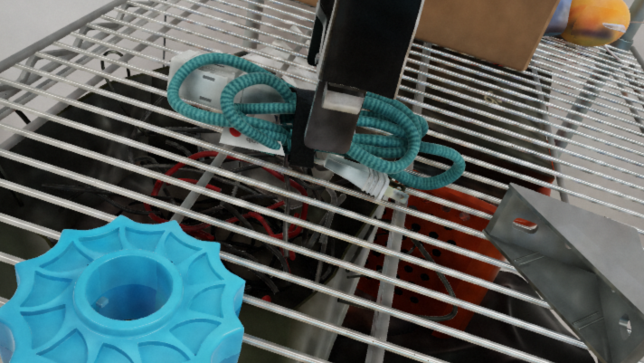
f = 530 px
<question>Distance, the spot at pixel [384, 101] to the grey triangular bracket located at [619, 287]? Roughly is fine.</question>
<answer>0.15 m</answer>
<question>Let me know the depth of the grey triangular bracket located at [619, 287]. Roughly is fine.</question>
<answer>0.25 m</answer>
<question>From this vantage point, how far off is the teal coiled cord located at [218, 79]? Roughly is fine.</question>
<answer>0.30 m</answer>
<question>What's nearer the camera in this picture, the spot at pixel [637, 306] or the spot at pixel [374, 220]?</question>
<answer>The spot at pixel [637, 306]</answer>
